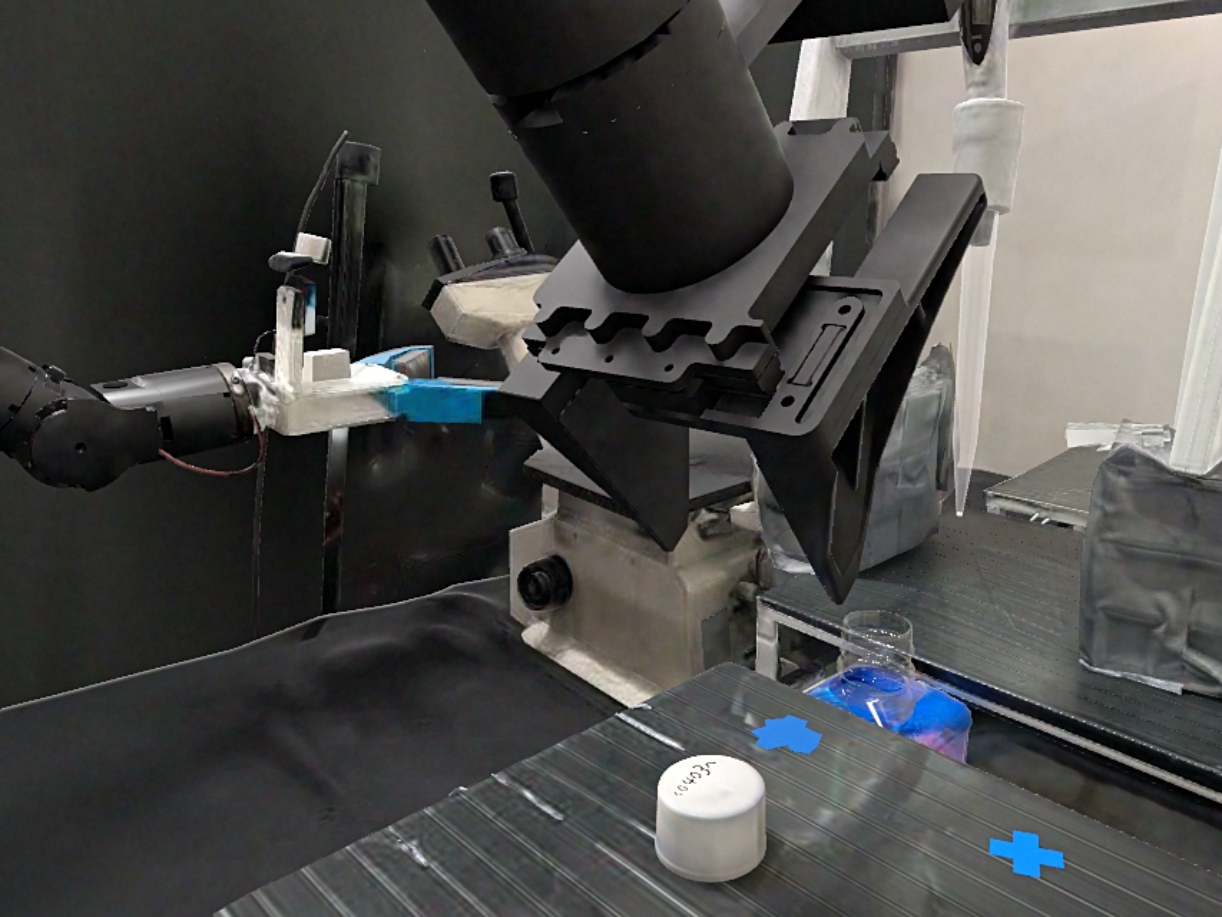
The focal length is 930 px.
The white bottle cap seen at (698, 843) has a width of 38 millimeters.
